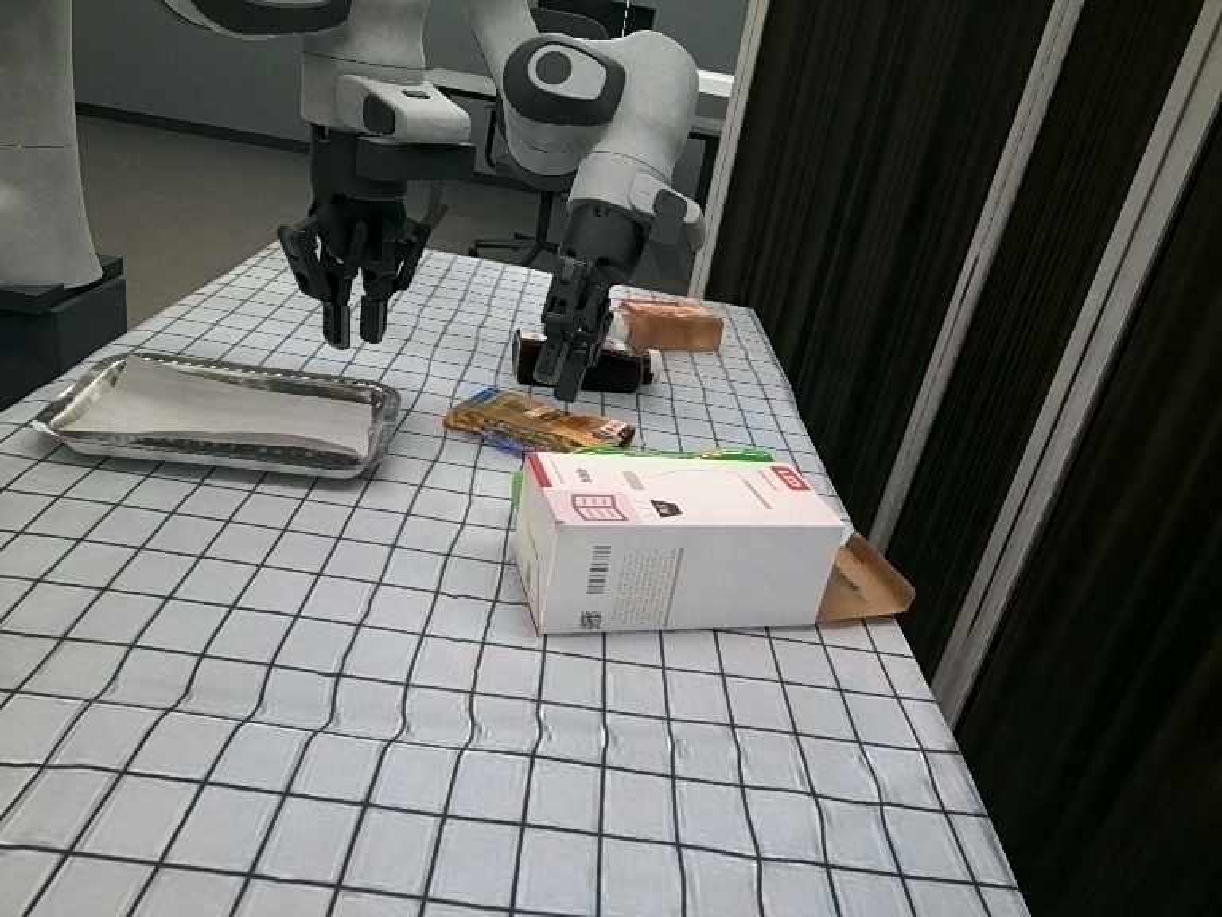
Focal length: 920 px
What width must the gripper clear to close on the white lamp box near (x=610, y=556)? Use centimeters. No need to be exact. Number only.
12
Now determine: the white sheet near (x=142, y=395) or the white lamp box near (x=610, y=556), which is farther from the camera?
white sheet
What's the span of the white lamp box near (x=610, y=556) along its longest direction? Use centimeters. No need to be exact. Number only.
22
